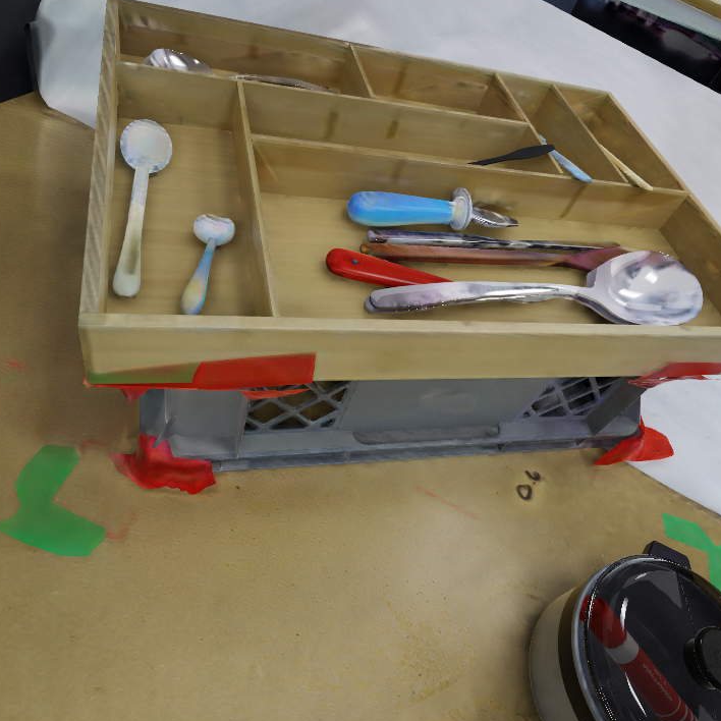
Question: Estimate the distance from the camera to the serving spoon @ (649,284). [cm] Reply in plain English.
Answer: From the viewpoint of this photo, the serving spoon @ (649,284) is 41.2 cm away.

Question: How far back from the lens is the red handled utensil @ (367,272) in cm? Reply in plain English.
Answer: The z-distance from the camera to the red handled utensil @ (367,272) is 35.3 cm.

Question: what depth is the brown utensil @ (388,253) at
[cm] Reply in plain English.
Answer: Seen from the camera, the brown utensil @ (388,253) lies at a depth of 36.9 cm.

Question: Tell me the distance from the viewpoint to the spot at pixel (585,58). [cm] Reply in plain English.
Answer: The estimated depth of the spot at pixel (585,58) from the camera is 106.0 cm.

Question: farther from camera: the blue handled utensil @ (453,211) than the spot at pixel (9,173)? Write 1 for yes and 0 for no.
Answer: 0

